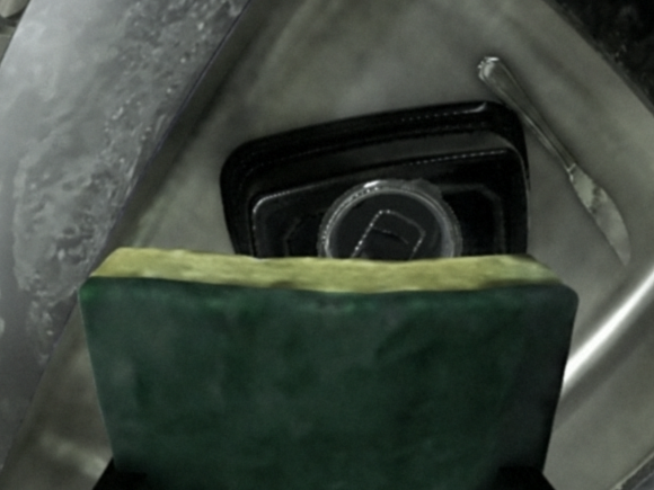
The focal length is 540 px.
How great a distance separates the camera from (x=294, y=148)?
1.175 feet

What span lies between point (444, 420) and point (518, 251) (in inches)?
12.04

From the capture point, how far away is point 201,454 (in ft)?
0.242

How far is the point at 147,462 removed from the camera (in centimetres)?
7.4

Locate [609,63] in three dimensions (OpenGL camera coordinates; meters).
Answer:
(0.135, 0.087, -0.222)

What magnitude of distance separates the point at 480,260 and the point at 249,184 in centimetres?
27.8

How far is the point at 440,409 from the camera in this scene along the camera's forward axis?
0.072 meters

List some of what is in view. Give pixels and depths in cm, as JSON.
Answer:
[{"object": "knife", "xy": [518, 92], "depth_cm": 35.3}]

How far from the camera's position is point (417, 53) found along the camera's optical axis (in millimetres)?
345

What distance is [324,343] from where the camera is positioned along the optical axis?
0.068m

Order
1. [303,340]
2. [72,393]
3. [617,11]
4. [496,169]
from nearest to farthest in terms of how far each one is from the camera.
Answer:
[303,340] < [617,11] < [496,169] < [72,393]

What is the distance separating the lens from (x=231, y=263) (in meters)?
0.077

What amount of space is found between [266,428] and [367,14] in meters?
0.318

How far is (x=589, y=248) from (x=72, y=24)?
1.325 ft

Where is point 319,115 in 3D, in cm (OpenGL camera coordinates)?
(-0.5, 8.8, -35.9)

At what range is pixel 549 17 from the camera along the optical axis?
0.838 feet

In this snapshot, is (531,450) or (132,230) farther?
(132,230)

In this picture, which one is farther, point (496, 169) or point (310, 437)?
point (496, 169)
